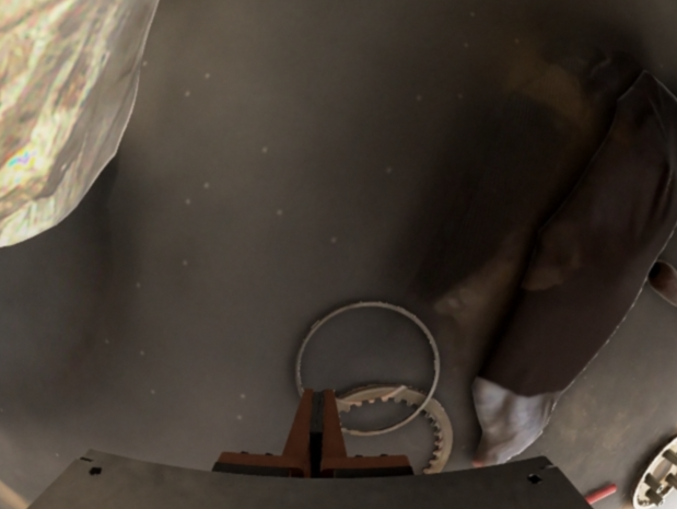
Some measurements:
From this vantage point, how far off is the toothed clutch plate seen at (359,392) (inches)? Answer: 10
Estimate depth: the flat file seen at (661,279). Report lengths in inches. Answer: 9
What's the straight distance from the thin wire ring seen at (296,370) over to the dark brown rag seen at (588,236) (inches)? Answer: 8
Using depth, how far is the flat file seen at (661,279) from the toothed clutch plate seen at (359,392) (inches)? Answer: 10
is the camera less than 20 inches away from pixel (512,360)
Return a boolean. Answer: True
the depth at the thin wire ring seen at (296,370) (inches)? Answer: 9
